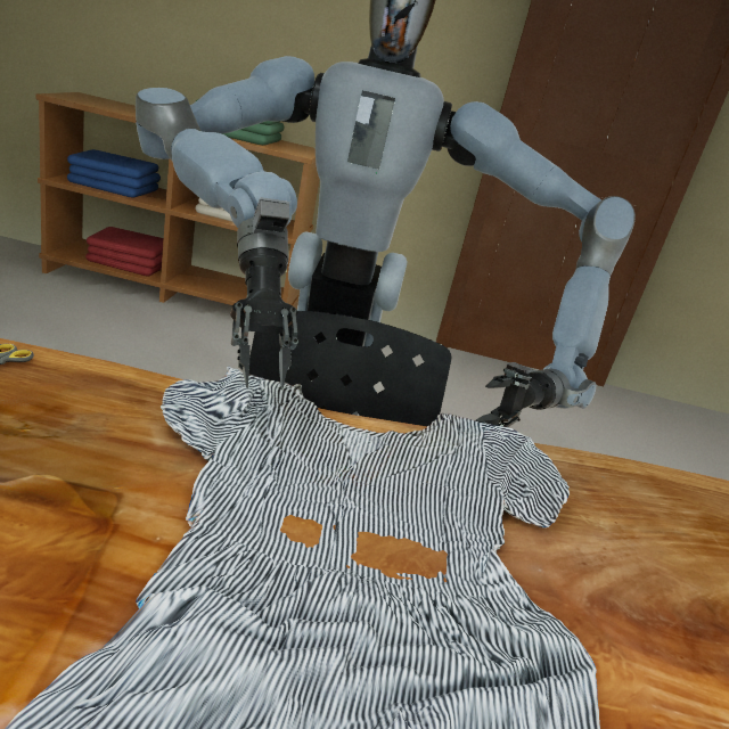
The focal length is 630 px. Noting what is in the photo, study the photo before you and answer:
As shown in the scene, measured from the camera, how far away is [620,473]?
111.7 cm

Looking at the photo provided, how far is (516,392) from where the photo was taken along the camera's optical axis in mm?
1104

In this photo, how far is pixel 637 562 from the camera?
0.902 meters

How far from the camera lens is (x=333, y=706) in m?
0.596

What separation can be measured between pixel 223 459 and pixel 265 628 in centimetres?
31.4

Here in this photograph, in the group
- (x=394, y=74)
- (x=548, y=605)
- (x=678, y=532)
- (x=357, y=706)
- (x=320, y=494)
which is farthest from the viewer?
(x=394, y=74)

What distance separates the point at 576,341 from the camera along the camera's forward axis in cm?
124.0

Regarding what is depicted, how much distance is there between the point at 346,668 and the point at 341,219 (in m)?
0.999

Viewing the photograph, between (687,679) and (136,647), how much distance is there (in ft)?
2.003

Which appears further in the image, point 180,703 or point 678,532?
point 678,532

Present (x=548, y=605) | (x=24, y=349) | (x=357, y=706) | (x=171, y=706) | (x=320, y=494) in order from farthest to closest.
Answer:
(x=24, y=349), (x=320, y=494), (x=548, y=605), (x=357, y=706), (x=171, y=706)

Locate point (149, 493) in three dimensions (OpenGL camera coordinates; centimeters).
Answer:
(-27.9, -16.8, -82.1)

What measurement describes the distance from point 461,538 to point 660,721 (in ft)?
0.988

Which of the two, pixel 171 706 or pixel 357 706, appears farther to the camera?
pixel 357 706

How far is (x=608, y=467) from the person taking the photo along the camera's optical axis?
1.127 meters

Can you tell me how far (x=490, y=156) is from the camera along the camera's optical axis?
1.338 meters

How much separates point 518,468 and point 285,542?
0.392 metres

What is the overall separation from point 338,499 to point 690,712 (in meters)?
0.477

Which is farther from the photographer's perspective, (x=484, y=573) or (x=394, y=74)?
(x=394, y=74)

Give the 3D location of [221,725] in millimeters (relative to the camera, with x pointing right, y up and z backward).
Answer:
(-122, -307, -539)

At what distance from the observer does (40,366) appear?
3.464ft

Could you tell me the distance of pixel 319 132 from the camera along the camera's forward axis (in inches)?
53.54

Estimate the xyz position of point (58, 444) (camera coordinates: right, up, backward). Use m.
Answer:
(-0.422, -0.111, -0.872)
